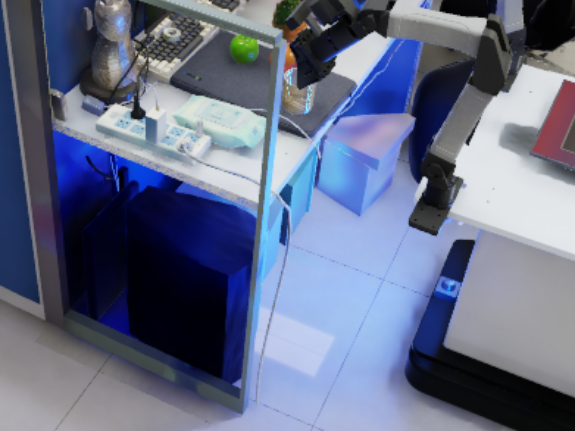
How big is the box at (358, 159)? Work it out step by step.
Physical span ≈ 33.5 cm
Edge pixels: (341, 205), (376, 115)
Span in pixels = √((376 - 341)² + (205 - 115)²) = 97 px
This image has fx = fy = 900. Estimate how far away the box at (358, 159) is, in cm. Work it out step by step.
Depth = focal length × physical span / span in pixels = 900 × 33.5 / 97 = 310.8 cm
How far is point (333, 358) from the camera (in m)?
2.58
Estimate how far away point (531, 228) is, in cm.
196.1
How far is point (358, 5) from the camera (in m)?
2.12
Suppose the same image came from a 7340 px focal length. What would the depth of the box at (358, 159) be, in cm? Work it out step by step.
Depth = focal length × physical span / span in pixels = 7340 × 33.5 / 97 = 2534.9 cm
